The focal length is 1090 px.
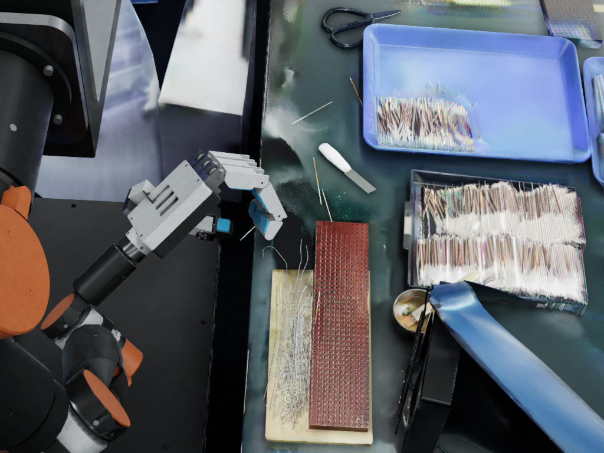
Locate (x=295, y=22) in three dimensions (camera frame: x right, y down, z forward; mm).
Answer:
(-10, -346, 1845)

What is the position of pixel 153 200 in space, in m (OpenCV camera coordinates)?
(-0.206, -0.037, 1.515)

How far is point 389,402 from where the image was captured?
4.724ft

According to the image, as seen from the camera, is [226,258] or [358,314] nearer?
[358,314]

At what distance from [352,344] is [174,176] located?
334 millimetres

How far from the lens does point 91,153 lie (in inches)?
52.26

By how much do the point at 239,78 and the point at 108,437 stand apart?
1.263m

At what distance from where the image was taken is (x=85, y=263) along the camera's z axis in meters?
2.011

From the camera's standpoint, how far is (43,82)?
45.08 inches

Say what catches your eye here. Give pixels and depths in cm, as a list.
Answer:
- red perforated board [333, 395]: 142.0 cm
- yellow board [286, 427]: 140.3 cm
- blue curved band [532, 390]: 124.6 cm
- blue tray [512, 95]: 177.2 cm
- black handled scissors [370, 19]: 184.7 cm

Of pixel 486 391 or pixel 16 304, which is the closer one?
pixel 16 304

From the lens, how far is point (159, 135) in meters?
2.490

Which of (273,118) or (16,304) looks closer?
(16,304)

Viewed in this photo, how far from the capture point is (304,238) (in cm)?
158.6

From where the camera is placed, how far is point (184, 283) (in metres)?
1.998

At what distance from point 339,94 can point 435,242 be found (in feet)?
1.070

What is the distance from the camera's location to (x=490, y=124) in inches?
68.21

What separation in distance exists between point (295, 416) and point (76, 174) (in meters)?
1.191
